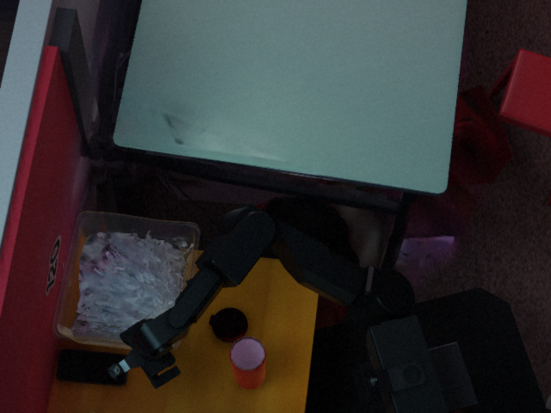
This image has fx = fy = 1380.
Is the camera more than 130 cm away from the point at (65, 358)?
yes
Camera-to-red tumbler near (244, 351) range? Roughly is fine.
318 cm
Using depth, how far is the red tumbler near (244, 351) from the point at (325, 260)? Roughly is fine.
31 cm
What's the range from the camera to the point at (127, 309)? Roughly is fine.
318 cm
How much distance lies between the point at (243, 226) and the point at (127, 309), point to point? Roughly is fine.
41 cm
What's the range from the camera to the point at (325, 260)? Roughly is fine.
305 cm
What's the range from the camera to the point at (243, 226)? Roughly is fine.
295 cm
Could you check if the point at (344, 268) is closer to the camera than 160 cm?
no
